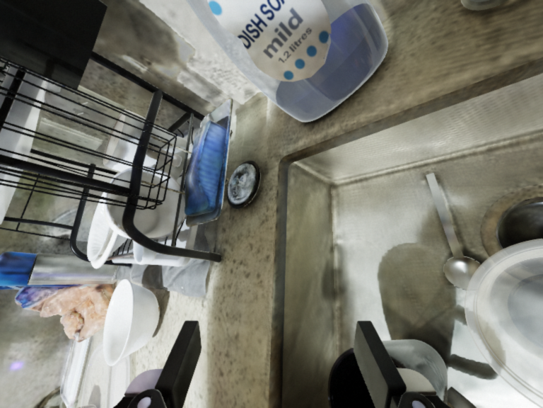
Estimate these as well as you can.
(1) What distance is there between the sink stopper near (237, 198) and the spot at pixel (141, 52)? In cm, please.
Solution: As the crow flies, the sink stopper near (237, 198) to the spot at pixel (141, 52) is 25.1 centimetres.
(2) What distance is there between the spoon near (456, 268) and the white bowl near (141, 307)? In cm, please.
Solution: As the crow flies, the spoon near (456, 268) to the white bowl near (141, 307) is 50.0 centimetres.
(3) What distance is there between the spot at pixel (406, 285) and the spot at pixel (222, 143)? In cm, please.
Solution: As the crow flies, the spot at pixel (406, 285) to the spot at pixel (222, 143) is 32.7 centimetres.
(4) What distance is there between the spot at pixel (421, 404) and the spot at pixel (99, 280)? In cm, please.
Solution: As the crow flies, the spot at pixel (421, 404) to the spot at pixel (99, 280) is 81.6 centimetres.
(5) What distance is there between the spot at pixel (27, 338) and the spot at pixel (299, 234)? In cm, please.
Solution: As the crow flies, the spot at pixel (27, 338) to the spot at pixel (299, 234) is 100.7 centimetres.
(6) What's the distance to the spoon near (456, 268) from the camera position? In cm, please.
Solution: The camera sees the spoon near (456, 268) at a depth of 29.8 centimetres.
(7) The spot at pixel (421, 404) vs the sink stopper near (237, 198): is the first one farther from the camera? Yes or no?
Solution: no
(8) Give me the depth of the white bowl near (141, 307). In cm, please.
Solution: In this image, the depth of the white bowl near (141, 307) is roughly 43.2 centimetres.
